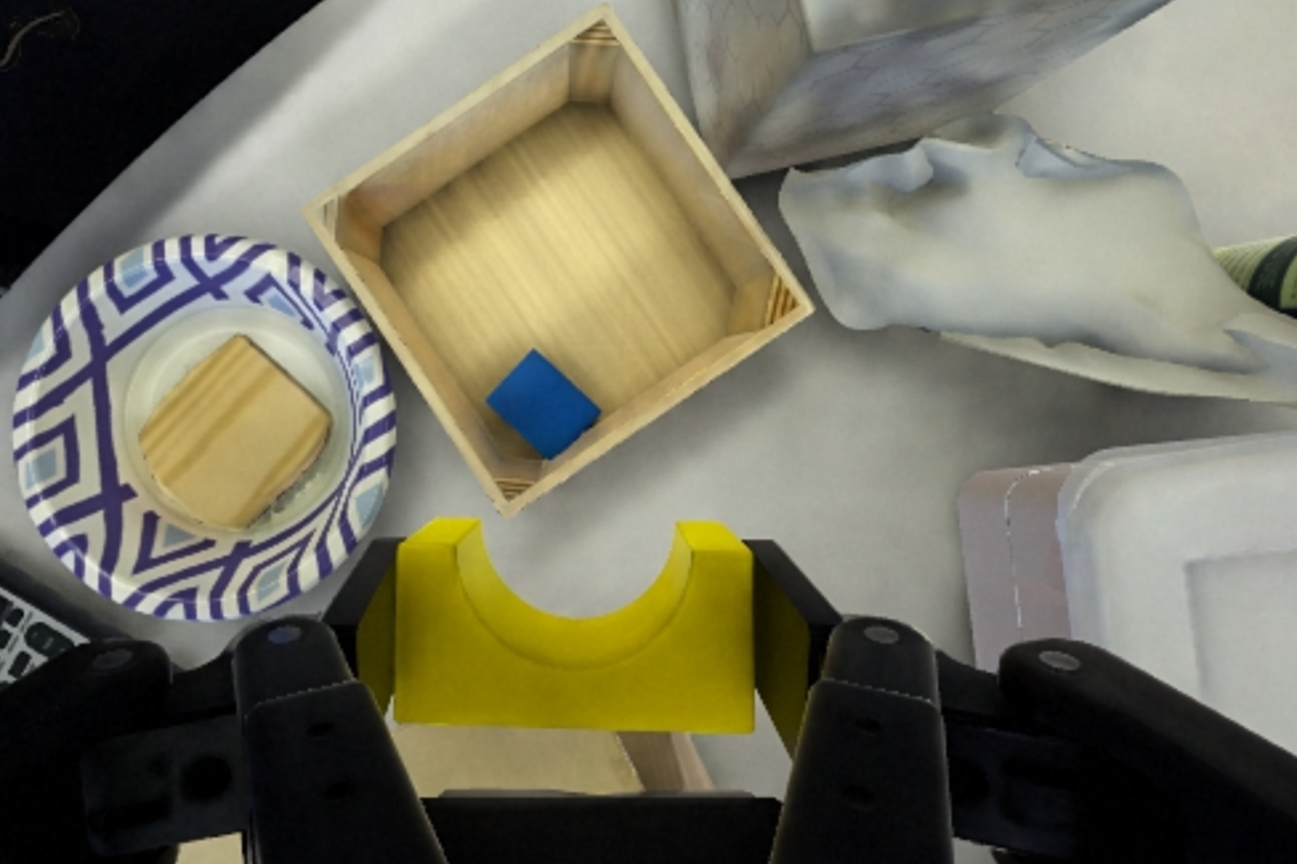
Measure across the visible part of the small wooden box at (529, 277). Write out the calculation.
Actual size ≈ 13.1 cm
Opposite edges: (404, 363), (712, 154)
Apparent size = √((712 - 404)² + (363 - 154)²) = 372 px
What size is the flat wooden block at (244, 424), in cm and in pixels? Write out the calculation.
Actual size ≈ 7.3 cm
Opposite edges: (170, 499), (292, 377)
Apparent size = √((292 - 170)² + (499 - 377)²) = 173 px
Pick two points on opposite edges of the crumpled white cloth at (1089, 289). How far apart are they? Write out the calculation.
Actual size ≈ 7.1 cm
Opposite edges: (1071, 374), (1118, 159)
Apparent size = √((1118 - 1071)² + (374 - 159)²) = 220 px
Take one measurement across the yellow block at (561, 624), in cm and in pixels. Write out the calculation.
Actual size ≈ 5.9 cm
Opposite edges: (396, 623), (754, 627)
Apparent size = √((754 - 396)² + (627 - 623)²) = 358 px
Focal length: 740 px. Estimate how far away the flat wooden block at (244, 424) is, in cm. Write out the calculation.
Depth = focal length × actual size / apparent size = 740 × 7.3 / 173 = 31.2 cm
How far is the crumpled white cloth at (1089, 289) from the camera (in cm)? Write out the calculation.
Depth = focal length × actual size / apparent size = 740 × 7.1 / 220 = 23.9 cm
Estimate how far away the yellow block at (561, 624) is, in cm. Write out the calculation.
Depth = focal length × actual size / apparent size = 740 × 5.9 / 358 = 12.2 cm
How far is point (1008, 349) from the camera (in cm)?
25.7
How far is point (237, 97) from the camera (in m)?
0.330
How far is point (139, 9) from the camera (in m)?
1.103
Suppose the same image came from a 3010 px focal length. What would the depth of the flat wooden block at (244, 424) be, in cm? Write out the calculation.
Depth = focal length × actual size / apparent size = 3010 × 7.3 / 173 = 127.0 cm
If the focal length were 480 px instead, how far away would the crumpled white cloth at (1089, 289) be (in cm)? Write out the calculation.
Depth = focal length × actual size / apparent size = 480 × 7.1 / 220 = 15.5 cm
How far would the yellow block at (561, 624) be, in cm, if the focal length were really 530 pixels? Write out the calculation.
Depth = focal length × actual size / apparent size = 530 × 5.9 / 358 = 8.7 cm
